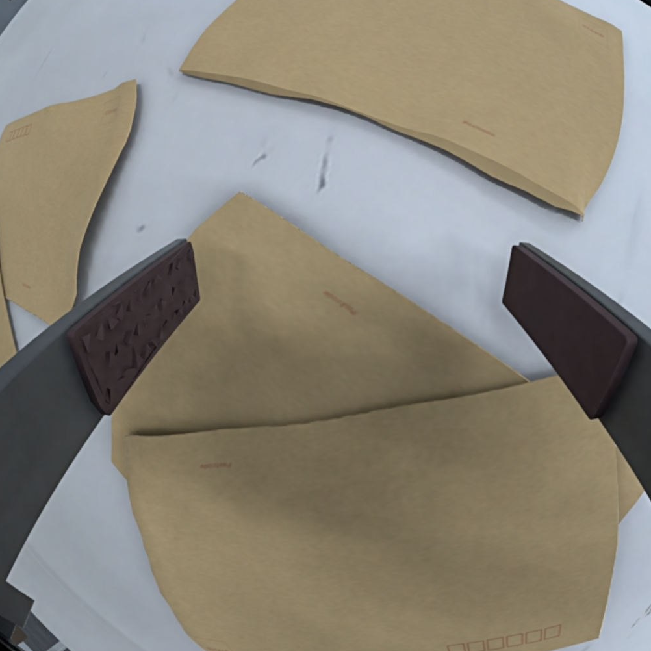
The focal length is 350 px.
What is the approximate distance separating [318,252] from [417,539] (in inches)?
4.86

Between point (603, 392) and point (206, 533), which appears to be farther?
point (206, 533)

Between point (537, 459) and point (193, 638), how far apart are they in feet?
0.695

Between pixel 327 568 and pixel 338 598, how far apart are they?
0.067 feet

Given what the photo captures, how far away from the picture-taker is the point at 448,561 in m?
0.116

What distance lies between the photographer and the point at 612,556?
9.3 centimetres

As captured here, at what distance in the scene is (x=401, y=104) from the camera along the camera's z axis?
0.420 feet

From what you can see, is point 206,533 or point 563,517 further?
point 206,533

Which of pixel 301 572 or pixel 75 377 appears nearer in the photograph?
pixel 75 377

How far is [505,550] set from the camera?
0.363 ft

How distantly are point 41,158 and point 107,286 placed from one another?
0.239 meters

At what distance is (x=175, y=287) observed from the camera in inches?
3.44

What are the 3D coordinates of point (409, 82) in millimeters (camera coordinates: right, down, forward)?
(37, -112, 129)

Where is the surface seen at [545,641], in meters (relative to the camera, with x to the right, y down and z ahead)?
(0.107, 0.168, 0.099)

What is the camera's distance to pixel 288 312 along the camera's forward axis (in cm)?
13.5

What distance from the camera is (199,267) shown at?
138mm

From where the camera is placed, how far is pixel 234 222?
0.135 m
